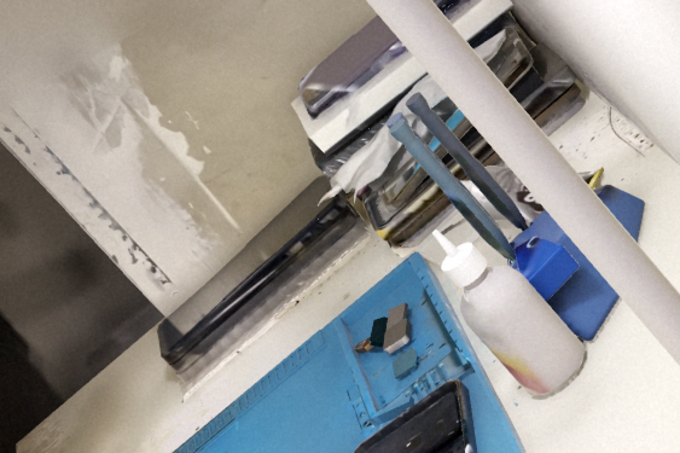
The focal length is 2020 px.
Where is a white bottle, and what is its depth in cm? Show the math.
Position in the image: (530, 359)
Edges: (477, 279), (566, 382)
Size in the image = √((566 − 477)² + (382 − 279)²) = 136 px
Real size ≈ 7.2 cm
Distance = focal length × real size ÷ size in the image = 2020 × 7.2 ÷ 136 = 106.9 cm
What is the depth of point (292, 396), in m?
1.250
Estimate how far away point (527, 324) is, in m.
1.017
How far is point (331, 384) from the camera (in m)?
1.225
